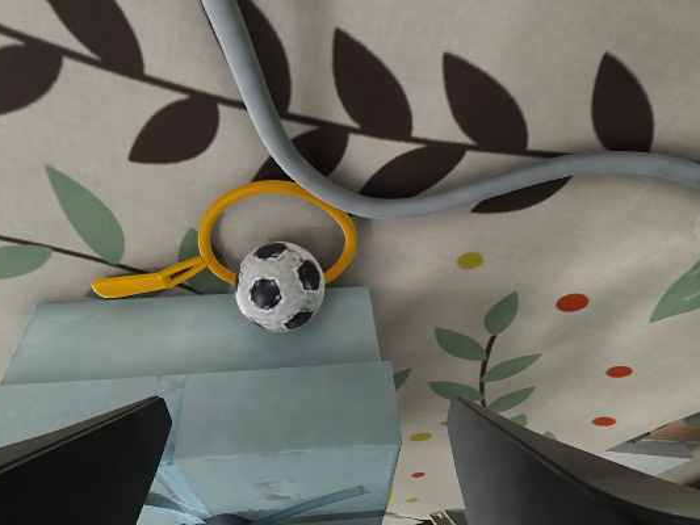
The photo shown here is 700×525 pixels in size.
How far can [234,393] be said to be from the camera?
171mm

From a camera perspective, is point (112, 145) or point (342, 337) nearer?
point (112, 145)

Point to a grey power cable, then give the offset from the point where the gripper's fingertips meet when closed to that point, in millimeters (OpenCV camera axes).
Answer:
[244,63], offset (-15, -87, -10)

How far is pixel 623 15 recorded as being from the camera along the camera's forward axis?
136 millimetres

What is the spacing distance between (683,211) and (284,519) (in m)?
0.208

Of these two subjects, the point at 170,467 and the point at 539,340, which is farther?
the point at 539,340

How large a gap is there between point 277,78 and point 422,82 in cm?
4.4

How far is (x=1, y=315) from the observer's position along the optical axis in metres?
0.205

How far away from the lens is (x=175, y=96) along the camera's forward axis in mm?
141

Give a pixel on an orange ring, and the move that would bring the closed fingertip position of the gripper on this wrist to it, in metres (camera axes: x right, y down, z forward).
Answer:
(129,286), offset (-0.078, -0.029, 0.065)

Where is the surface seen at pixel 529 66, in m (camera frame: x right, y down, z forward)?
(0.054, -0.059, 0.145)

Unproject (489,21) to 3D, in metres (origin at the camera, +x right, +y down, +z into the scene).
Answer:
(0.039, -0.068, 0.134)

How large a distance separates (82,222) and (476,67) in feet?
0.477

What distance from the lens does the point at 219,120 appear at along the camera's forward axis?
0.147 meters

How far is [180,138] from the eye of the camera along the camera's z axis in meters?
0.151

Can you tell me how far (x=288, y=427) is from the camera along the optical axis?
0.163 metres

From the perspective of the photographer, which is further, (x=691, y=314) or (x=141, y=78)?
(x=691, y=314)

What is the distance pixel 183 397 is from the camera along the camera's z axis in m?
0.169

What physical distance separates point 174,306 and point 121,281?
0.077ft
